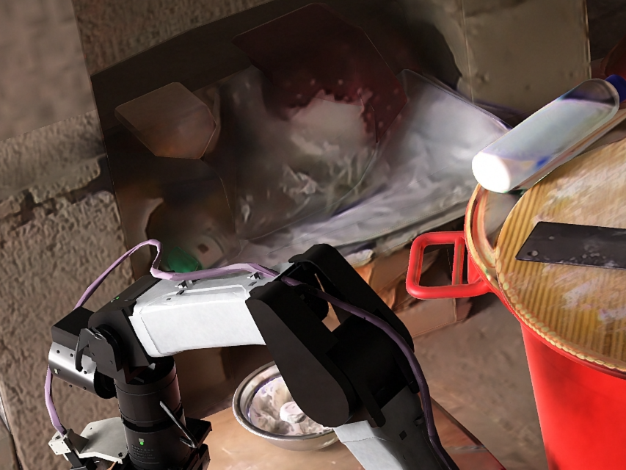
(1) Work out how much farther the clear plastic bag at pixel (295, 145) lies from the camera than the black cleaver at pixel (551, 239) does. Round it.
Solution: 0.7 m
(2) Give me the depth of the spot at pixel (282, 98). Round it.
Solution: 2.7 m
(3) Can you tell how much farther the camera is from the spot at pixel (559, 465) than from the spot at pixel (199, 328)? Round it.
Solution: 0.4 m
(4) Quick one: the spot at pixel (470, 116) nearer the lens than the spot at pixel (274, 421)?
Solution: no
(5) Estimate the camera's range to the spot at pixel (493, 249). Round it.
Solution: 2.0 m
(6) depth of the spot at pixel (566, 95)
Round it.
Solution: 2.1 m
(7) What's the length of the vector from the spot at pixel (199, 328) to the clear plastic bag at pixel (295, 145)? Round it.
Solution: 0.9 m
